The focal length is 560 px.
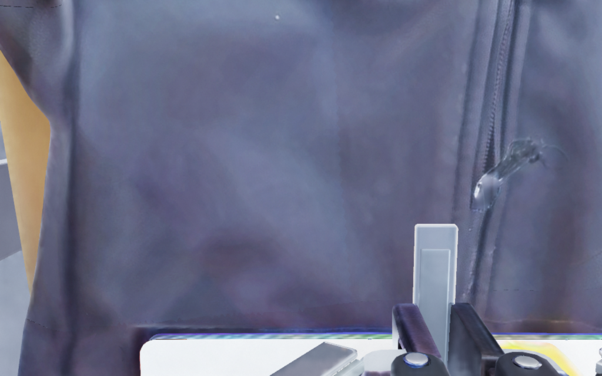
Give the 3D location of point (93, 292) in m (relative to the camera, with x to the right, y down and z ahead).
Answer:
(-0.085, 0.043, 0.230)

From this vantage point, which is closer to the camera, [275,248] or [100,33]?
[100,33]

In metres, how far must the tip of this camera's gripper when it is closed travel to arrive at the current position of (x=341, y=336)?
0.079

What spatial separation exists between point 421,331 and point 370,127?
101 mm

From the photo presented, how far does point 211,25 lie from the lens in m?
0.205

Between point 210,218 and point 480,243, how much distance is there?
11.3cm

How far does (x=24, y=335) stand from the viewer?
252mm

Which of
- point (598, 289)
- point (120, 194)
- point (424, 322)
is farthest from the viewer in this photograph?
point (598, 289)

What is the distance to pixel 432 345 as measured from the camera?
136mm

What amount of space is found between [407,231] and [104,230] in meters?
0.121

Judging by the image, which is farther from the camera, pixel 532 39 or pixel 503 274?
pixel 503 274

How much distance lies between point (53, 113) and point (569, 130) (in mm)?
198

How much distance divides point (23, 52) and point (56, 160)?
0.042 meters

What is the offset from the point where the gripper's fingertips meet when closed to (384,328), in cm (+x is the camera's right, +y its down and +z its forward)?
(-0.2, 1.8, 7.7)

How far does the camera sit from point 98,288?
0.230 metres

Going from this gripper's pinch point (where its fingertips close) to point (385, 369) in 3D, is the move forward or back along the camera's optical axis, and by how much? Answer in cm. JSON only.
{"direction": "back", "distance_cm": 3.6}

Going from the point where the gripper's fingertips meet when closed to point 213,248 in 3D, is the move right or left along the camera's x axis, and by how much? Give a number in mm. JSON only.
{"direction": "left", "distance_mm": 73}

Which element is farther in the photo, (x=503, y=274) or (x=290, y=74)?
(x=503, y=274)

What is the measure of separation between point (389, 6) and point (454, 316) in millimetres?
122

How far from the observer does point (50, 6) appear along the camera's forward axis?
0.202 metres

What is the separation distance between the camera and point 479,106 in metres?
0.218

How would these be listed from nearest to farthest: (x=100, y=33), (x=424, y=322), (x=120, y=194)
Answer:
(x=424, y=322) → (x=100, y=33) → (x=120, y=194)

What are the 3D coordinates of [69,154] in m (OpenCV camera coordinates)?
(-0.083, -0.012, 0.201)

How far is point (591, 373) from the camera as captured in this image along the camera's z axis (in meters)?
0.234

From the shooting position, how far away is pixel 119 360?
9.60 inches

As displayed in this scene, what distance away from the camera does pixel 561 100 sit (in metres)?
0.224

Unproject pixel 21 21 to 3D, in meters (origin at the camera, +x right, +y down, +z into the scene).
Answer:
(-0.098, -0.058, 0.196)
